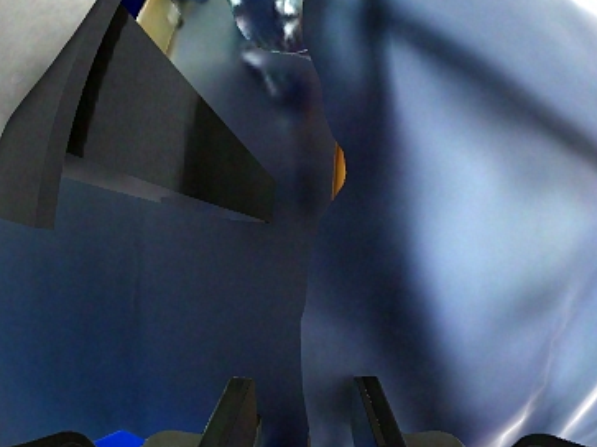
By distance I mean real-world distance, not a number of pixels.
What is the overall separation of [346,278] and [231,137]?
0.441 m

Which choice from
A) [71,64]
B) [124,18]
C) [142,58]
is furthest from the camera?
[142,58]

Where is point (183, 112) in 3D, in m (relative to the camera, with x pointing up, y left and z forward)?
(0.126, 0.135, 0.304)

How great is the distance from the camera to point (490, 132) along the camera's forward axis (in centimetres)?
7.8

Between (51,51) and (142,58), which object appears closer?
(51,51)

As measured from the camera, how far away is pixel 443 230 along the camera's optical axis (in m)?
0.077

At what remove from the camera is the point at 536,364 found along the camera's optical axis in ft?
0.225

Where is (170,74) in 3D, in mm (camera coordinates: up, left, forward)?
(154, 137, 261)

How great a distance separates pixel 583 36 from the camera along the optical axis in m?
0.072

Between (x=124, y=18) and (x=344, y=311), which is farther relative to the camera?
(x=124, y=18)

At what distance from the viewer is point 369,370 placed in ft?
0.261

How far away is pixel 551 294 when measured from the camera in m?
0.070

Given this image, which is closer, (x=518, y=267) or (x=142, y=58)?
(x=518, y=267)

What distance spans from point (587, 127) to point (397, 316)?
0.106 m

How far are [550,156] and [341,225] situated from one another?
81mm

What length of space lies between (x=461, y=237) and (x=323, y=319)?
0.047 m

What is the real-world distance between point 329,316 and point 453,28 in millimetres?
108

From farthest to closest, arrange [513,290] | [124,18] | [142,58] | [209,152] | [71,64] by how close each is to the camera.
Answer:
[209,152] → [142,58] → [124,18] → [71,64] → [513,290]

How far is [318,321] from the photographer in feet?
0.274

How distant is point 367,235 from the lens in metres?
0.081

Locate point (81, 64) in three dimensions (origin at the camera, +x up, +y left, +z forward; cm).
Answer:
(7.4, 10.7, 10.0)

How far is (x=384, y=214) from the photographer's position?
0.265 feet

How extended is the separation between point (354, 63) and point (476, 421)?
12.7 centimetres
